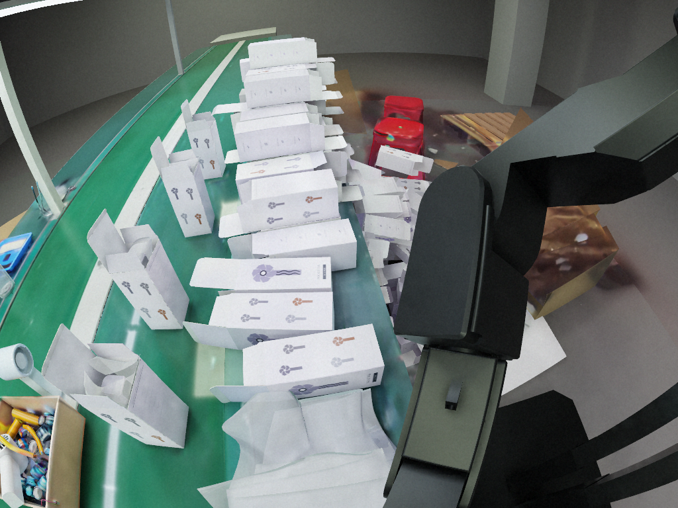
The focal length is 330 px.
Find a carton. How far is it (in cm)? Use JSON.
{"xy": [296, 192], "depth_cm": 60.7}
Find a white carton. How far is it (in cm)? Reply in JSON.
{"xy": [344, 361], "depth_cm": 43.8}
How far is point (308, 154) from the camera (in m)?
0.714
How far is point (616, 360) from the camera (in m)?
1.172
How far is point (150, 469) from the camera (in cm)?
37.3
